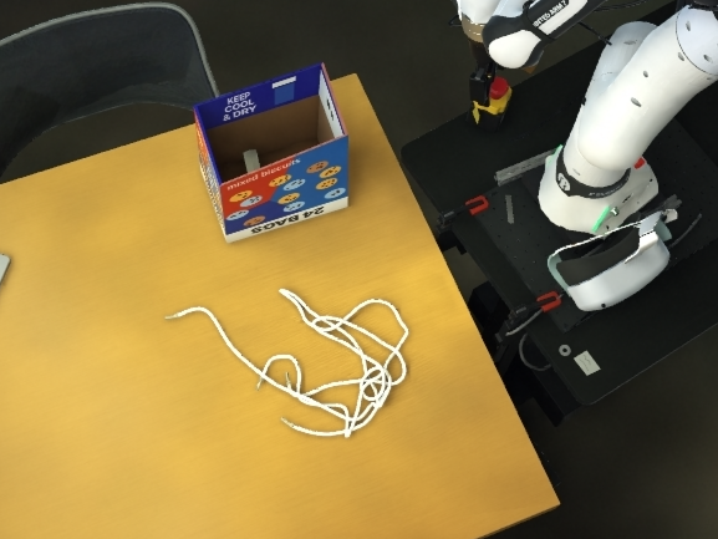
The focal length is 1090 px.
[INFO] depth margin the spot at column 566, row 473 over the white string at column 310, row 402: 3 ft.
[INFO] distance from camera to the headset at column 635, row 268: 6 ft.
[INFO] the biscuit box at column 300, row 103 camera depth: 6 ft.
[INFO] nearer of the spot at column 194, row 173 and the spot at column 673, row 522: The spot at column 194, row 173.
[INFO] depth at the grey seat at column 172, row 64: 7 ft.
[INFO] the spot at column 584, row 61 z distance from camera: 7 ft.
[INFO] camera-to-spot at column 681, row 310 distance: 6 ft.
